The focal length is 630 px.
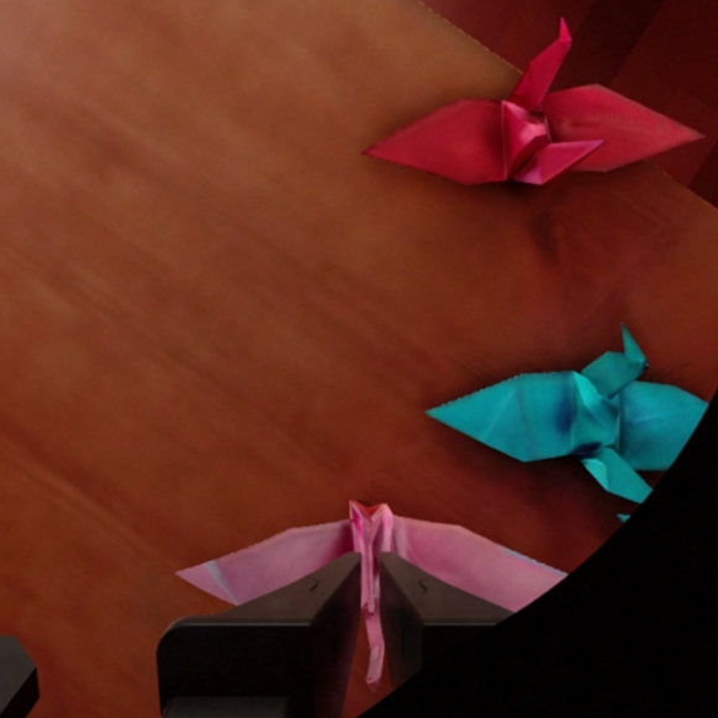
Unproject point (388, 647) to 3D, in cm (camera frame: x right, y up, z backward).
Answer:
(0.8, -7.3, -16.2)

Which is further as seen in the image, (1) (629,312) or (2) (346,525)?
(1) (629,312)

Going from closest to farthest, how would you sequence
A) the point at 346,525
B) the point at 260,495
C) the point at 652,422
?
the point at 346,525 < the point at 652,422 < the point at 260,495

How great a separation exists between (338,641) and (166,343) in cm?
16.5

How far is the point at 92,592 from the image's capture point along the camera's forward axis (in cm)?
27.8

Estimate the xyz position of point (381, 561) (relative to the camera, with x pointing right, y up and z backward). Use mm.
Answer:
(6, -55, -174)

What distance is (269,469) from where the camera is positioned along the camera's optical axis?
0.272m

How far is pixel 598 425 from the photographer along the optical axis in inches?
9.52

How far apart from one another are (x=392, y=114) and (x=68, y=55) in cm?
14.1

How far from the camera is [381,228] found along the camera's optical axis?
0.867 feet

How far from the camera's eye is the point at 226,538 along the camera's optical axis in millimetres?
274

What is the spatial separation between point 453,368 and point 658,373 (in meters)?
0.086

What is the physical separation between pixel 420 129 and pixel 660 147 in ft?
0.311

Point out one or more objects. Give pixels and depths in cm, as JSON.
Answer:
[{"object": "red origami crane", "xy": [435, 140], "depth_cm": 24.1}, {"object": "teal origami crane", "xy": [611, 447], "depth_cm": 24.2}]

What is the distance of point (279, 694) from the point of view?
0.393 ft

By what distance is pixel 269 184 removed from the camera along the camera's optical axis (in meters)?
0.266

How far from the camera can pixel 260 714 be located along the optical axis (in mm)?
116

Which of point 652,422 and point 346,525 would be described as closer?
point 346,525
